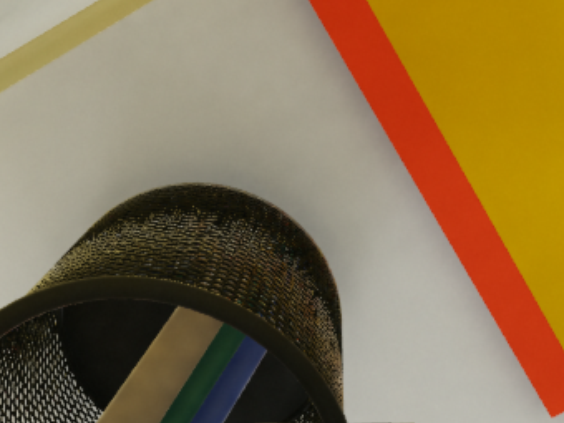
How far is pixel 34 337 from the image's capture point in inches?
9.86

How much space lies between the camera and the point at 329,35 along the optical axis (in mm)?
267

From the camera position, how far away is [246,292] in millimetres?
191

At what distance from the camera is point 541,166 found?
274 mm

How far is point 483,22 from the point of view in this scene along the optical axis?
0.264 m

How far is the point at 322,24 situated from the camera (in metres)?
0.266

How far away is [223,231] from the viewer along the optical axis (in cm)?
22.1

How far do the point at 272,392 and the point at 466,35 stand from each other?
121 mm

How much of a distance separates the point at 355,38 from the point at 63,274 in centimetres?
11.7

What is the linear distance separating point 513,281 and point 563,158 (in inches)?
1.61

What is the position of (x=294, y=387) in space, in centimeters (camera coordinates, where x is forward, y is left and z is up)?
(27.7, -0.4, -5.4)

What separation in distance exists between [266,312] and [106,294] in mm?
33

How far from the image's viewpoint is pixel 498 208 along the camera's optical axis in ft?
0.911

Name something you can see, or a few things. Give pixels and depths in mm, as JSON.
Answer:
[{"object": "highlighter", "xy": [138, 417], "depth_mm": 214}, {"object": "black mesh pen holder", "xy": [145, 261], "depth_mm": 191}]

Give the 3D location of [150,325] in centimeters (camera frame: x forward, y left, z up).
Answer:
(27.5, 3.9, -3.4)
